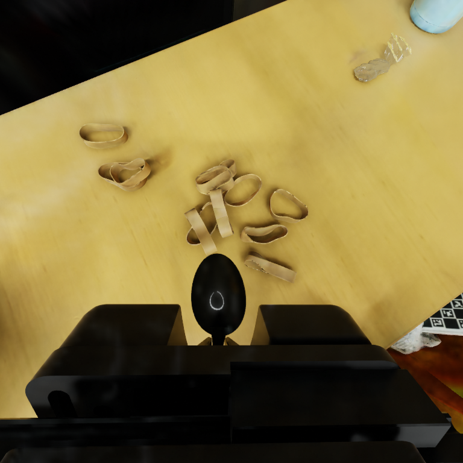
[request] Depth-wise, the black spoon at <216, 272> or the oval rubber band at <238, 204>: which comes first?
A) the black spoon
B) the oval rubber band
[reply] A
[request] Planning a pinch grasp on the brown rubber band at <87, 126>: how wide is it? Round it.
[reply] 0.03 metres.
[request] What distance is the flattened rubber band at <195, 225> from the camera at?
A) 0.12 metres
B) 0.23 metres
[reply] B
